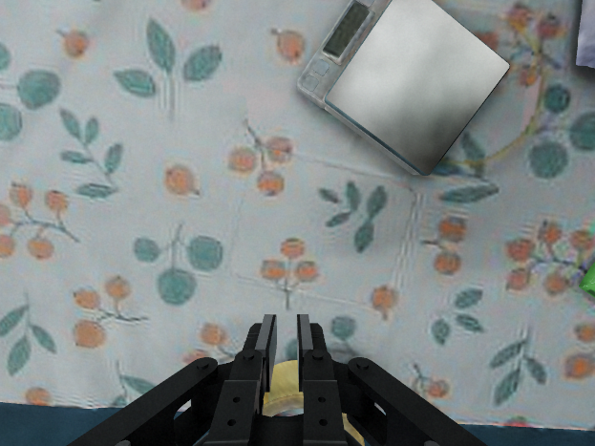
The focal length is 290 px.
The distance from the camera to the silver scale at pixel 411,99 is twenty-one centimetres.
Pixel 142,329 sits twenty-six centimetres from the camera.
Comparing pixel 281,56 and pixel 268,367, the smaller distance from the camera belongs to pixel 268,367.
Going straight from the silver scale at pixel 411,99 to pixel 164,304 covers twenty-six centimetres.
